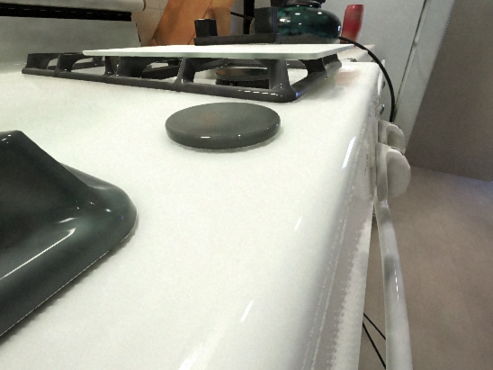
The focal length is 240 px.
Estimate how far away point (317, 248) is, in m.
0.06
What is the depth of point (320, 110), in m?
0.17
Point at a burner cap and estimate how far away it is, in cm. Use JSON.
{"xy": [213, 134], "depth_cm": 11.1}
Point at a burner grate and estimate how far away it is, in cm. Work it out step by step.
Pixel: (135, 71)
Opposite edges: (105, 80), (327, 77)
Span in the image = sqrt((327 - 105)^2 + (80 - 77)^2) = 222 px
Real span ≈ 24.9 cm
Depth = focal length * real span / span in the image = 240 * 24.9 / 222 = 26.9 cm
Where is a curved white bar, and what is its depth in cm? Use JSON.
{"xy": [402, 369], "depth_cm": 15.5}
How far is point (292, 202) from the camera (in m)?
0.07
